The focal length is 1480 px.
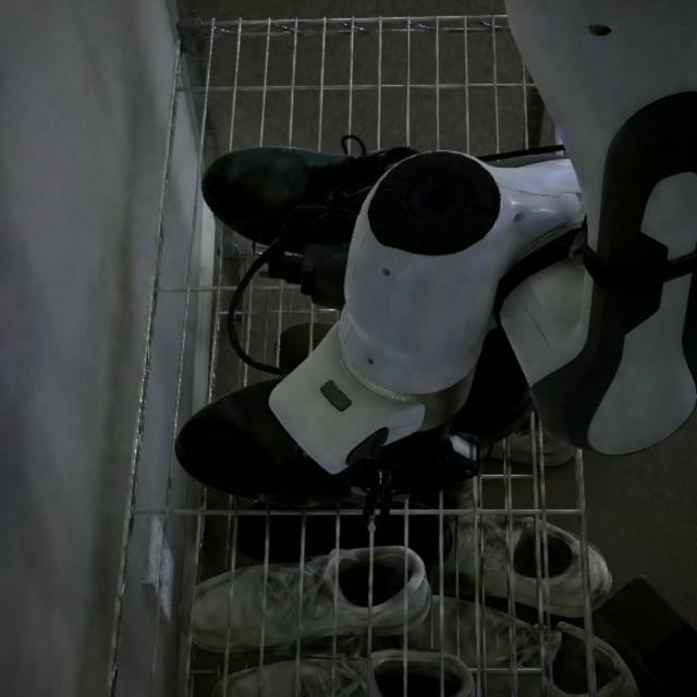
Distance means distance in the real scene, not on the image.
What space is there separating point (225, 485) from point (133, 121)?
48.0 cm

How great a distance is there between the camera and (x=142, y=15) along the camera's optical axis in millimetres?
1646

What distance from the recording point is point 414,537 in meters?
1.659

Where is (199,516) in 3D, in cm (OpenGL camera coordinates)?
(-13.1, -14.8, -130.3)

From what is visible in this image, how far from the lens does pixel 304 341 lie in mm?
1821

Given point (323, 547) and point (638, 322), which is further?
point (323, 547)

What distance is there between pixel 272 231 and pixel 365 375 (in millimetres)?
560

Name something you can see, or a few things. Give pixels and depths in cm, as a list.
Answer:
- wire shoe rack (535, 104): 168.0 cm

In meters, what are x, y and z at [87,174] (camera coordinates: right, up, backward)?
(-0.236, 0.157, -1.340)

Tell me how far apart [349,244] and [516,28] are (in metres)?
0.330

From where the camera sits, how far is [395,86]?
5.070 ft

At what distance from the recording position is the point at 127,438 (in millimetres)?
1498

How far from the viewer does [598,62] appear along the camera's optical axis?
0.656m

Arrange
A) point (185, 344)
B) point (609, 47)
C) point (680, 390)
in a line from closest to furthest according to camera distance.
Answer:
1. point (609, 47)
2. point (680, 390)
3. point (185, 344)

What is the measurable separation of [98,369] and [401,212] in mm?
634

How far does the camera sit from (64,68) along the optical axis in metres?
1.258

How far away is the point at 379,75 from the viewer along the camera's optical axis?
1.549 metres

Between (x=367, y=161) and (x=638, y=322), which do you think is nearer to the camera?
(x=638, y=322)
